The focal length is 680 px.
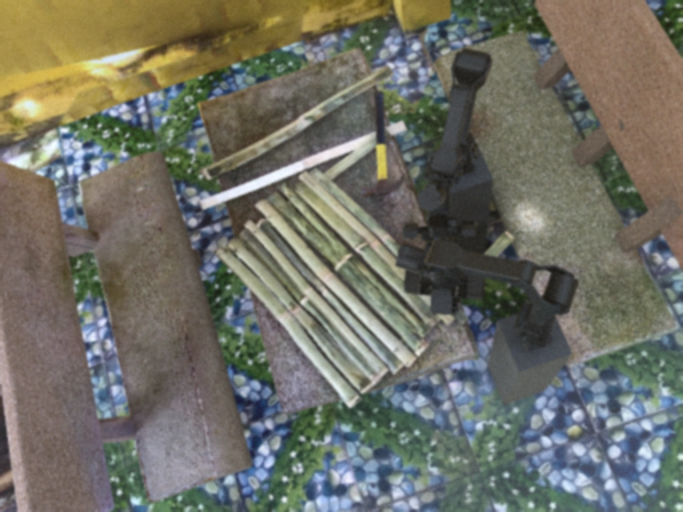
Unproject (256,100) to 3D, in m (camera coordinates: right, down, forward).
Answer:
(-0.261, -0.479, 2.100)

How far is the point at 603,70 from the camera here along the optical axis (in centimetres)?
197.2

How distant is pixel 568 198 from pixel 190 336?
123.1 centimetres

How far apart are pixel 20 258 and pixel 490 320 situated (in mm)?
1506

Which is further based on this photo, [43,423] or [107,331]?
[107,331]

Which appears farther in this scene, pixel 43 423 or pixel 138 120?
pixel 138 120

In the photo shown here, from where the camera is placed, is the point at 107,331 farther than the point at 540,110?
Yes

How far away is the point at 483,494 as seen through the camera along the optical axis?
216.1cm

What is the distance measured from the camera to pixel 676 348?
2.208 meters

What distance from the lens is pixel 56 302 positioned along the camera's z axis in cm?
203.3

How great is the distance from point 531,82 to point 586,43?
0.773 ft

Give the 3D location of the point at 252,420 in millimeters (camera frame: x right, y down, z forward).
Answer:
(-309, 574, 2371)

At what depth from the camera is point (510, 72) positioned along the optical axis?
2234 millimetres

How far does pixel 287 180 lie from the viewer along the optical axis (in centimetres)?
198.7

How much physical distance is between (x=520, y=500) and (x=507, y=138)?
1140 millimetres

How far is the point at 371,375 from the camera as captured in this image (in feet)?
5.650

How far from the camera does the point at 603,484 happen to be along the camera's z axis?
2.112 metres
